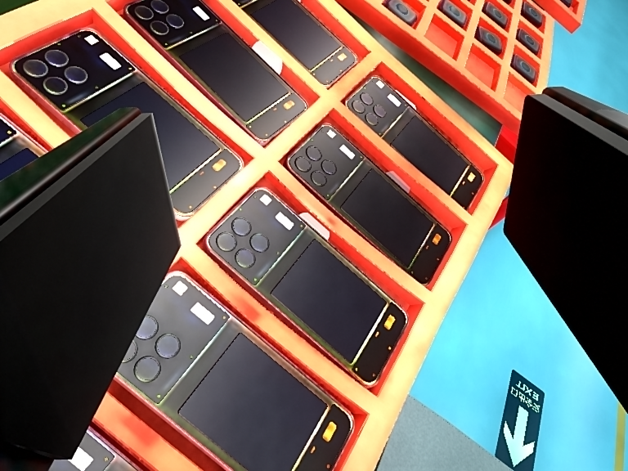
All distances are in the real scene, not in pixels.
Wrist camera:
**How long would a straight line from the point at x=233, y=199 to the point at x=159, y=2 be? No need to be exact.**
20 cm.

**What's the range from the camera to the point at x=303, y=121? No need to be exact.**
42 cm.

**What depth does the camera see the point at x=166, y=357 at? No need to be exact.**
29 cm.

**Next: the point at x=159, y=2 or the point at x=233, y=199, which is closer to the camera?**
The point at x=233, y=199.

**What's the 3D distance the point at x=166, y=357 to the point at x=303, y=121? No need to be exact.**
24 cm.

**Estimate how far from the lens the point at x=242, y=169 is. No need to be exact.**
37 cm.

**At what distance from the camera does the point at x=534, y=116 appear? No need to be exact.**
8 cm.

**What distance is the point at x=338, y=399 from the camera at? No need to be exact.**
33 cm.

